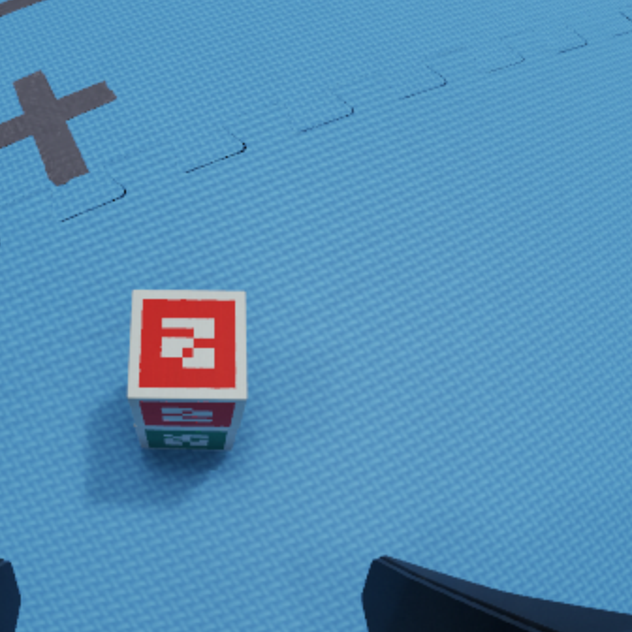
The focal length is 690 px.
Using depth, how far is the red cube at (198, 386) from the point at (155, 459), in cm? Reply in plain English. Around 6.6cm, point to point.
Find the depth of the red cube at (198, 386). In cm, please. Reply in plain English. It's 18.4cm away.
How far back from the lens is the point at (155, 459), in cm? Reply in plain English. It's roughly 23.6cm from the lens.
What is the depth value of the point at (501, 371), in cm? Reply in plain English. 27.3cm or so.
